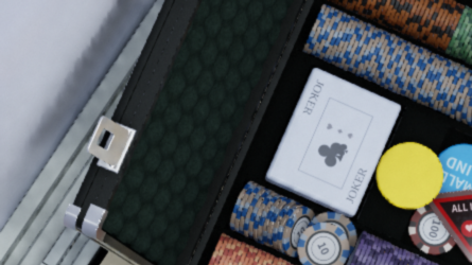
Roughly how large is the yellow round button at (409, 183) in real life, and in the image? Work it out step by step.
Real span ~ 5.1 cm
Endpoints: (409, 142), (409, 209)
Apparent span = 209 - 142 = 67 px
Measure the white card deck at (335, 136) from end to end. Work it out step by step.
Real span ~ 9.2 cm
Endpoints: (308, 199), (358, 85)
Apparent span = sqrt((358 - 308)**2 + (199 - 85)**2) = 124 px
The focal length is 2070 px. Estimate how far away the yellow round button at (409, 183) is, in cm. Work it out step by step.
Distance = focal length * real span / apparent span = 2070 * 5.1 / 67 = 157.6 cm
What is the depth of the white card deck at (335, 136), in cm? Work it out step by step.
Distance = focal length * real span / apparent span = 2070 * 9.2 / 124 = 153.6 cm
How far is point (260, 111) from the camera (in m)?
1.529
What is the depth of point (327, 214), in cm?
153.5
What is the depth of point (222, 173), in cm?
151.6
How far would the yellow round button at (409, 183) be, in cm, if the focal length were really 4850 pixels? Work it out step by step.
Distance = focal length * real span / apparent span = 4850 * 5.1 / 67 = 369.2 cm
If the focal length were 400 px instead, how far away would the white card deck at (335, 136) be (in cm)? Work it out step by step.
Distance = focal length * real span / apparent span = 400 * 9.2 / 124 = 29.7 cm
